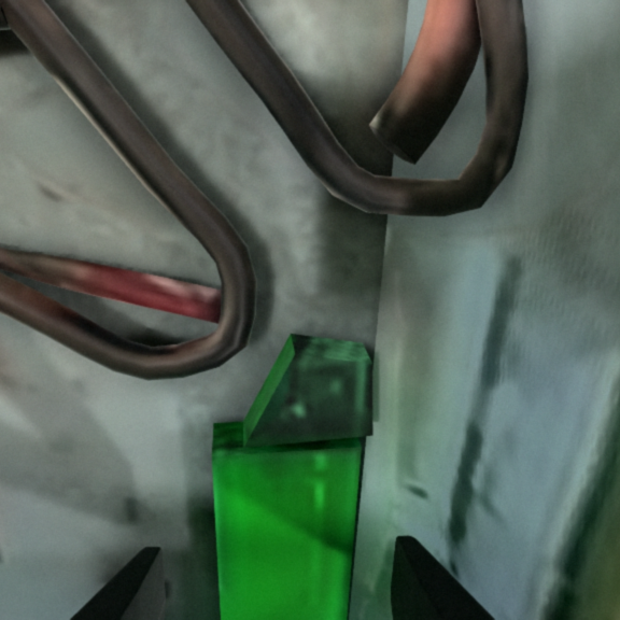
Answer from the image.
<question>In your own frame, how far and which ways do you need to move to touch point x=378, y=366? Tell me briefly.</question>
<answer>That's 0.018 m right, 0.033 m up and 0.013 m forward.</answer>
<question>Shift needed to aim at point x=145, y=33, excluding any forward motion? Tell me briefly.</question>
<answer>Shift 0.018 m left and 0.087 m up.</answer>
<question>how far forward must the claw go to be level with point x=145, y=33
Tell me briefly.</question>
<answer>0.010 m ahead.</answer>
